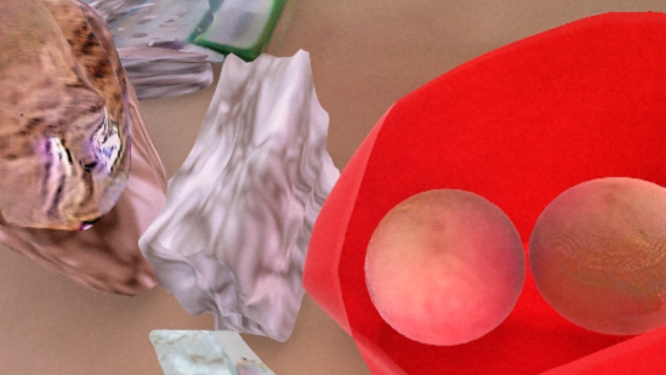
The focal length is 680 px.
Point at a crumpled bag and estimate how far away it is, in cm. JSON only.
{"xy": [238, 171], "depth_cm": 30.5}
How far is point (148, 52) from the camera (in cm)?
50.7
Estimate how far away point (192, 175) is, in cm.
31.5
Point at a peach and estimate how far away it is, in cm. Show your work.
Position in the image: (474, 265)
Edges: (364, 267), (524, 267)
Apparent size = 524 - 364 = 160 px
Real size: about 6.5 cm
Depth = focal length * real size / apparent size = 680 * 6.5 / 160 = 27.6 cm
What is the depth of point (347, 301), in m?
0.32
